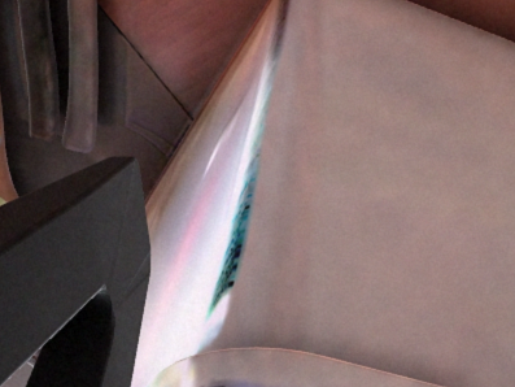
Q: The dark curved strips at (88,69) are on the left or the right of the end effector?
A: Left.
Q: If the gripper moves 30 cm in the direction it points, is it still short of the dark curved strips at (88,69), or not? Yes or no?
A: No.
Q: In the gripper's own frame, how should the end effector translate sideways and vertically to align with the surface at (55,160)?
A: Left: 12.3 cm, then down: 14.0 cm.
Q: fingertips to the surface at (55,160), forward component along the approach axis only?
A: About 22.4 cm.
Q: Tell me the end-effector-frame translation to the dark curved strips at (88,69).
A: Left: 9.4 cm, then down: 8.5 cm, then forward: 19.2 cm.
